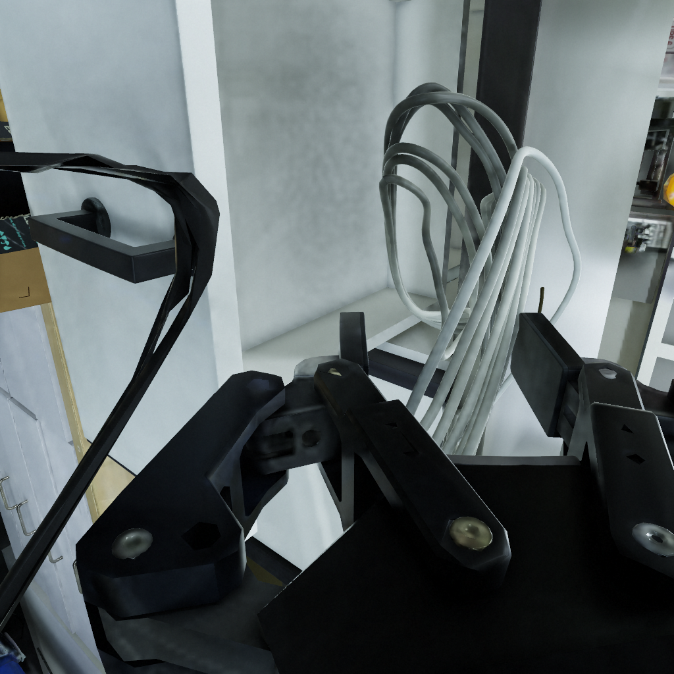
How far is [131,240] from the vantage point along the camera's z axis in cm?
24.8

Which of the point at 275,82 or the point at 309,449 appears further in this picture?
the point at 275,82

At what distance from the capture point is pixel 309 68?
410 mm

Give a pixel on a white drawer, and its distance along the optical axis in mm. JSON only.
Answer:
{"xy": [22, 468], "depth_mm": 1293}

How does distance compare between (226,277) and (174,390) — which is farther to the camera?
(174,390)

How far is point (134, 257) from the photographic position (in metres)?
0.193

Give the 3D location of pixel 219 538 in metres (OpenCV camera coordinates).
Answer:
(-0.017, 0.030, 0.078)

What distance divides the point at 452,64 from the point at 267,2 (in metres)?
0.175

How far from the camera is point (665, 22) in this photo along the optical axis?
1.798 ft

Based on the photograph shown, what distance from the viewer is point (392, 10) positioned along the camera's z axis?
0.469 meters

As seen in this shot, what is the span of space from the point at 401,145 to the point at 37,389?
108.0 cm

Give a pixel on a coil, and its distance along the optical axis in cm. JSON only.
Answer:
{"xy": [520, 200], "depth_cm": 16.3}

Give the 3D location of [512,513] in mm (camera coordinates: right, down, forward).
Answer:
(28, 29, 85)

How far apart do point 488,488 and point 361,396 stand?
33mm

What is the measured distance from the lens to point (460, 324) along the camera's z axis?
276mm

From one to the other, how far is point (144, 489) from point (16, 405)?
1.278 m

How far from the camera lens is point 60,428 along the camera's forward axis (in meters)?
1.021

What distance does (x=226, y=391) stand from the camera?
0.377 feet

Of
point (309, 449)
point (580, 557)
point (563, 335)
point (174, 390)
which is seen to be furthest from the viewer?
point (563, 335)
